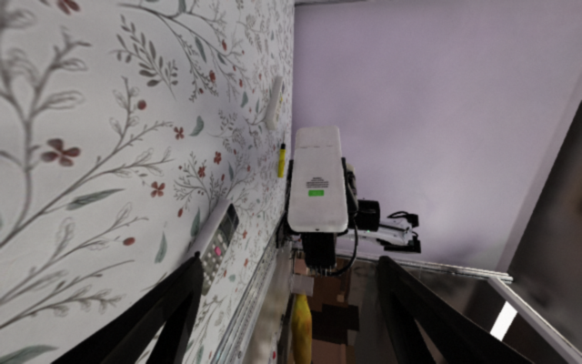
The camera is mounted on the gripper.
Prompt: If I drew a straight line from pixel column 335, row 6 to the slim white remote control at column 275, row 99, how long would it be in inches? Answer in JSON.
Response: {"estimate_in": 21.0}

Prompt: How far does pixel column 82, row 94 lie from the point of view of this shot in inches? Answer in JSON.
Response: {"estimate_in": 4.0}

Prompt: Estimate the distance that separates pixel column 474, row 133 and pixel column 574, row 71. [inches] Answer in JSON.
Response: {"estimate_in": 11.9}

